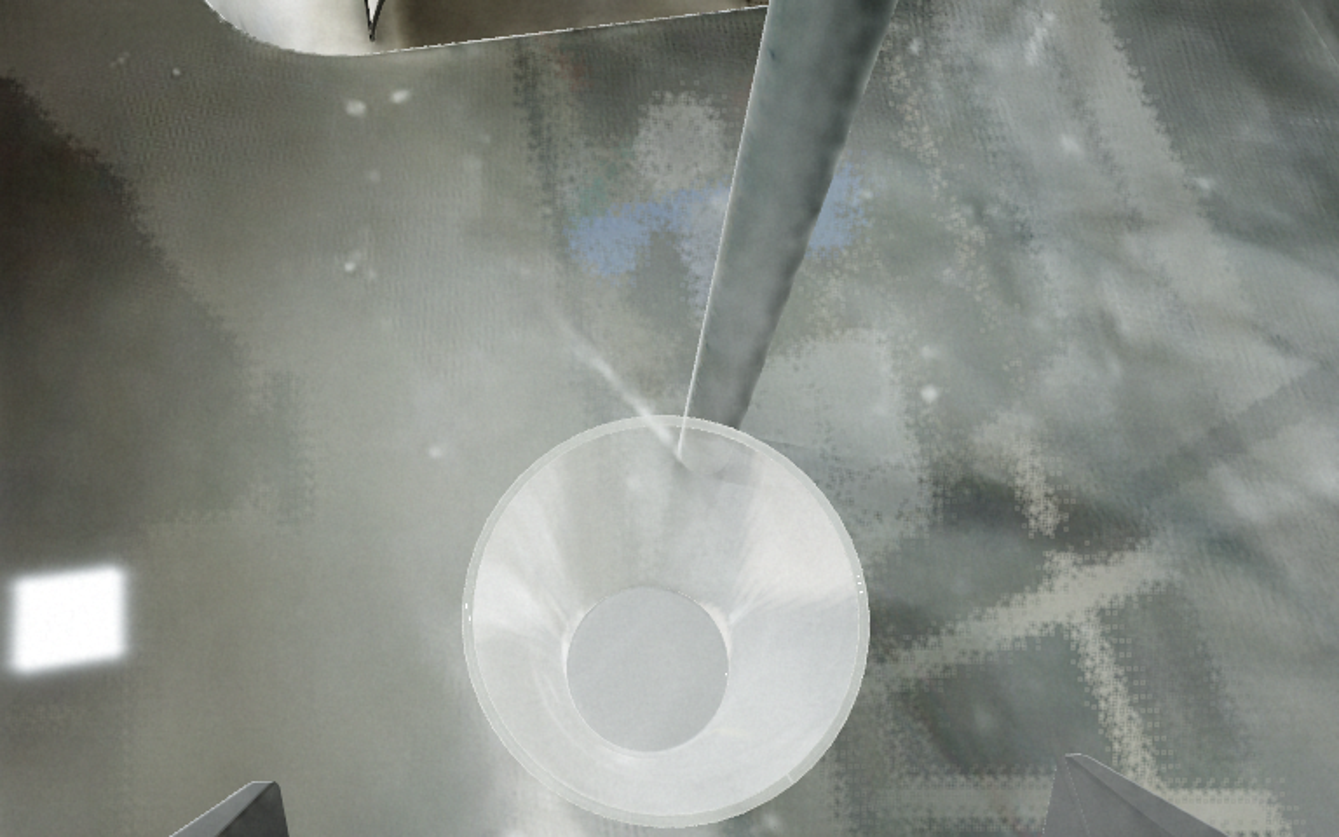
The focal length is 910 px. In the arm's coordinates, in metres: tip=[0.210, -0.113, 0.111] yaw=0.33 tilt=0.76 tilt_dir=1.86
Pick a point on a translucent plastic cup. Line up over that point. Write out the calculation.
Translucent plastic cup: at (647, 616)
Where the gripper would land: (649, 806)
Offset right in the picture: about 0.003 m
Offset up in the picture: about 0.046 m
Picture right, in the arm's axes = (cos(yaw), sin(yaw)) = (cos(0.33), sin(0.33)) = (0.946, 0.324)
Picture up, in the arm's axes = (-sin(yaw), cos(yaw)) = (-0.324, 0.946)
Move = offset right * picture right + offset up * picture up = 0.003 * (0.946, 0.324) + 0.046 * (-0.324, 0.946) = (-0.012, 0.044) m
New position = tip + move = (0.210, -0.113) + (-0.012, 0.044) = (0.198, -0.069) m
Distance to move = sqrt((-0.012)^2 + 0.044^2) = 0.046 m
Lined up already (within 0.02 m)? 0.046 >= 0.02, so no
